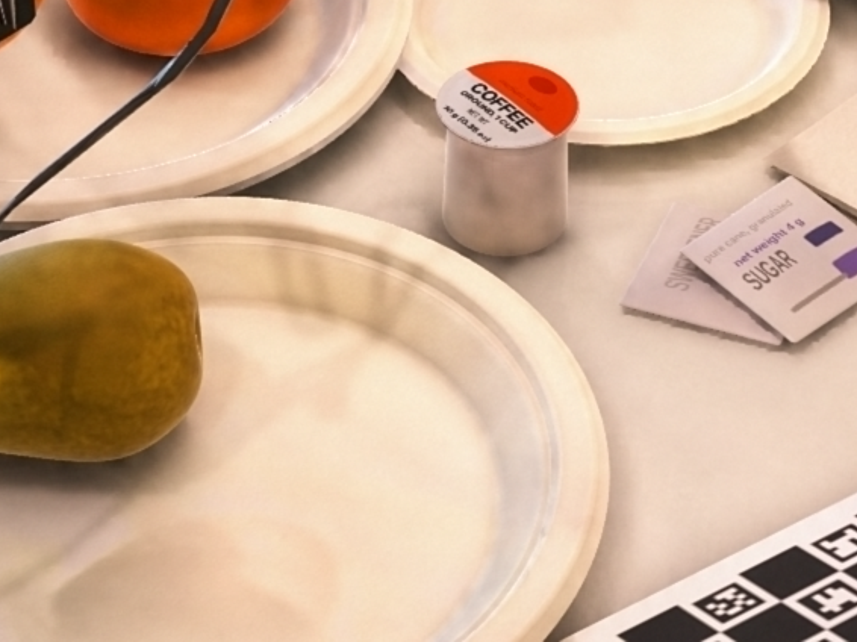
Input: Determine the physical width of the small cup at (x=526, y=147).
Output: 3.7 cm
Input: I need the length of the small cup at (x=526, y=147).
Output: 5.9 cm
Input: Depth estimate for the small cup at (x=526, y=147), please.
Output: 95.4 cm
